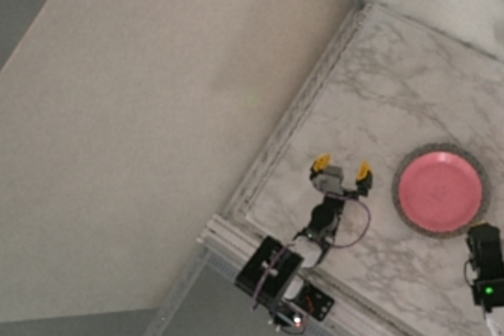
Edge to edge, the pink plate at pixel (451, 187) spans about 0.7 feet.
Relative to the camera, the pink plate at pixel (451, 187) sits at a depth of 4.9 feet.
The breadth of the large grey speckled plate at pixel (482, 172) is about 0.8 feet.
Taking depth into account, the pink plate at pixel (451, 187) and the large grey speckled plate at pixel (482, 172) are 0.3 feet apart.
